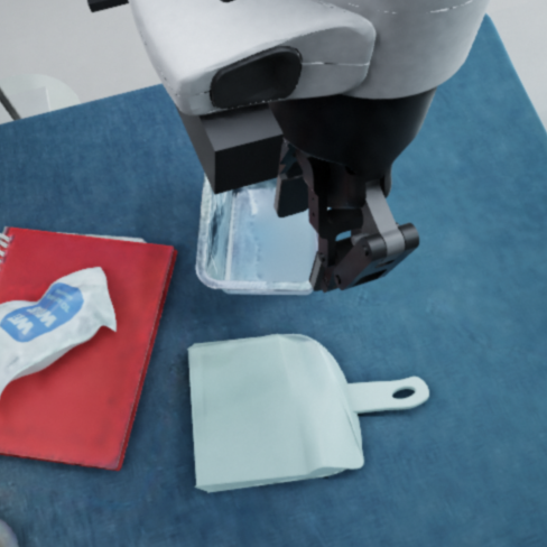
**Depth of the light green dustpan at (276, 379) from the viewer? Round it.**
24 inches

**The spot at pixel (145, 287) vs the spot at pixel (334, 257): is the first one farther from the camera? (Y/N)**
Y

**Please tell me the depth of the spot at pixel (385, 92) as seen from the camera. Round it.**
10 inches

